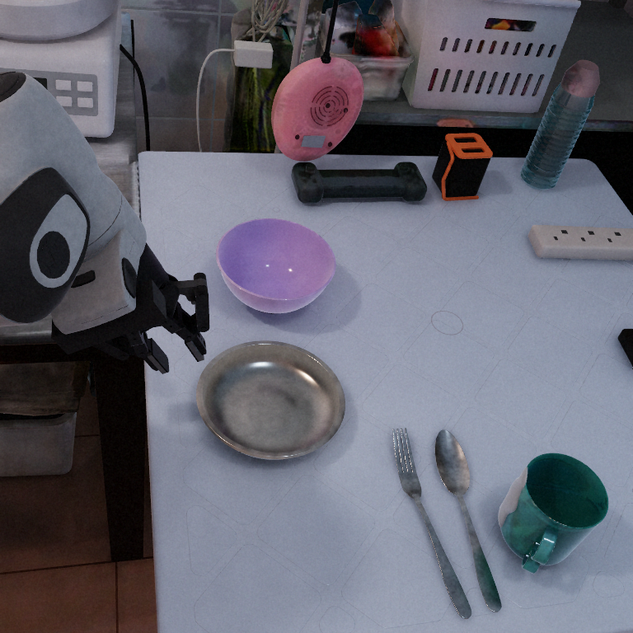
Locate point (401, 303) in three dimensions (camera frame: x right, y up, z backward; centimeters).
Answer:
(11.6, 1.7, -103.1)

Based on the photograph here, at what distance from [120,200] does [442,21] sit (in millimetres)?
696

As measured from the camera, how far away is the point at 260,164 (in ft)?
3.95

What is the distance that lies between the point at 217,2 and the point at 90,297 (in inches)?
43.99

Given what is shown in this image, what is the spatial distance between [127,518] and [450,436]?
0.74 metres

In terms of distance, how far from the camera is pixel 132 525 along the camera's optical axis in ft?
4.56

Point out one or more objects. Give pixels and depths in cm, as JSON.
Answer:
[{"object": "blue water bottle", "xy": [560, 128], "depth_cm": 118.2}, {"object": "purple bowl", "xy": [253, 266], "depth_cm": 101.3}, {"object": "silver metal plate", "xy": [238, 388], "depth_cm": 88.7}, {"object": "green mug", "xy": [549, 504], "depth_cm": 82.4}, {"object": "silver fork", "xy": [412, 480], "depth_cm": 83.6}]

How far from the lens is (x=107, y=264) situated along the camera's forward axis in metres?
0.60

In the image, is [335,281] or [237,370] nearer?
[237,370]

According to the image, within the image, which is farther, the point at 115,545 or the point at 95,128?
the point at 115,545

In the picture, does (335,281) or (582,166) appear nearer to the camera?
(335,281)

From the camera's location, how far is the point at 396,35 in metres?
1.18

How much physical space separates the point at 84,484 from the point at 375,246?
886 millimetres

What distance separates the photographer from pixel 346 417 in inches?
34.81

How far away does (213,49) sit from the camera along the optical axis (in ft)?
5.23

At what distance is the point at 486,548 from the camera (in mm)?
794

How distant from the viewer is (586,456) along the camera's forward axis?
89.8 centimetres

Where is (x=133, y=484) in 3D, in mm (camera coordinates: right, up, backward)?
(-309, -283, -1275)
